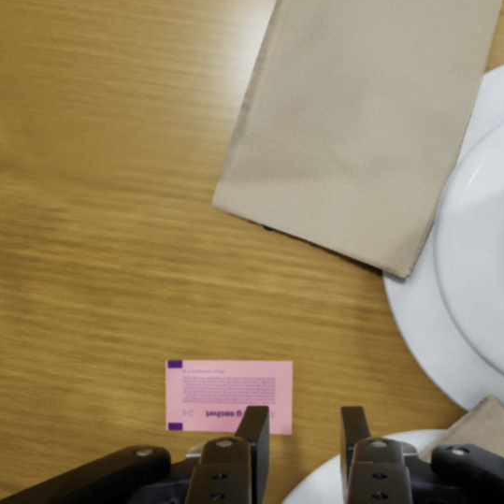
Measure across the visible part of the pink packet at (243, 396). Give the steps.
Physical size ≈ 6.1 cm
Edges: (165, 395), (291, 397)
Size in the image = √((291 − 165)² + (397 − 395)²) = 126 px
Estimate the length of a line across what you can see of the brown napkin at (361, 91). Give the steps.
Physical size ≈ 10.7 cm
Edges: (257, 58), (468, 125)
Size in the image = √((468 − 257)² + (125 − 58)²) = 221 px
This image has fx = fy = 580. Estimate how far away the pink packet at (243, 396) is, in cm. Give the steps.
Distance = focal length × physical size / size in the image = 580 × 6.1 / 126 = 28.1 cm
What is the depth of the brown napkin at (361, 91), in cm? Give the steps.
Distance = focal length × physical size / size in the image = 580 × 10.7 / 221 = 28.1 cm
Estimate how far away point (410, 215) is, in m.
0.271
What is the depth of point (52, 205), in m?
0.283
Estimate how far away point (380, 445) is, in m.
0.142
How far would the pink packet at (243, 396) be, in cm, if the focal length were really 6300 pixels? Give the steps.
Distance = focal length × physical size / size in the image = 6300 × 6.1 / 126 = 305.0 cm
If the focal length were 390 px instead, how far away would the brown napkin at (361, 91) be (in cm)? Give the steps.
Distance = focal length × physical size / size in the image = 390 × 10.7 / 221 = 18.9 cm
